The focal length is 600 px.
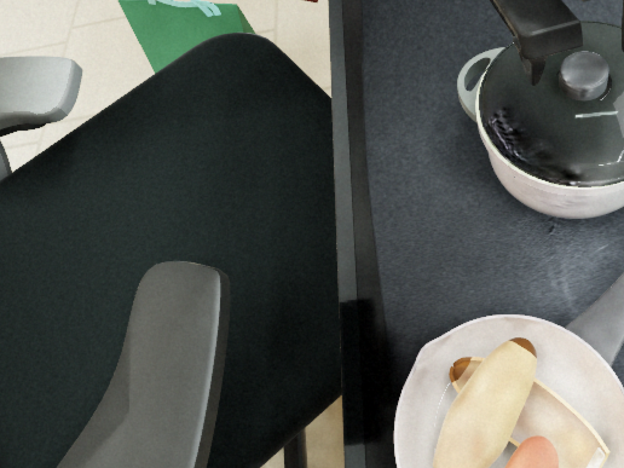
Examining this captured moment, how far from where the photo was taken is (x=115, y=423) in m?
0.489

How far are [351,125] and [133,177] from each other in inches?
16.19

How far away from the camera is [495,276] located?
1.160ft

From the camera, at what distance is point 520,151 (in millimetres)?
310

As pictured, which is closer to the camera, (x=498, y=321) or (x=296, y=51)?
(x=498, y=321)

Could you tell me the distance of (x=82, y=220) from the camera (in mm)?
761

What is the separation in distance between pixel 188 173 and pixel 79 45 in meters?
1.241

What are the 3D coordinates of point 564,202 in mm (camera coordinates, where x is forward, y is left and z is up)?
(324, -144, 18)

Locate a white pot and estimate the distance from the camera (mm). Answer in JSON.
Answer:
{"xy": [531, 189], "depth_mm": 328}

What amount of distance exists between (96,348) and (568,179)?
539mm

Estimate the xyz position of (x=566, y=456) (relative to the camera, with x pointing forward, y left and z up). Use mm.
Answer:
(300, -130, -112)

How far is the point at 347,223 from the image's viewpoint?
1.317 ft

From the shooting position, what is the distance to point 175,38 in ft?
4.246

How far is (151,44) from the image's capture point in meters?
1.345

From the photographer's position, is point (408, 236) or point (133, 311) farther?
point (133, 311)

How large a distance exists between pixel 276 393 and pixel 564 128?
1.301 feet

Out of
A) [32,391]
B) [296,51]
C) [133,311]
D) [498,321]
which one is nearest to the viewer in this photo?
[498,321]

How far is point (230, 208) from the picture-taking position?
0.703 metres
